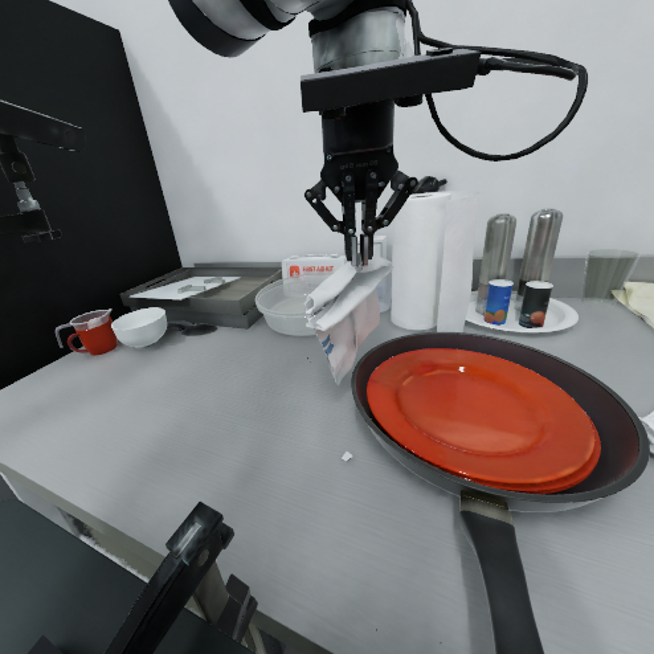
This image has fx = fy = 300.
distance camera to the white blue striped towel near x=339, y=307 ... 39.6 cm
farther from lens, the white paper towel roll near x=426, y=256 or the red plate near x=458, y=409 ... the white paper towel roll
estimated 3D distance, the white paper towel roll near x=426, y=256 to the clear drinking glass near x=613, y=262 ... 37.7 cm
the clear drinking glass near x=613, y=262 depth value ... 69.9 cm
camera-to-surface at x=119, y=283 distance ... 86.0 cm
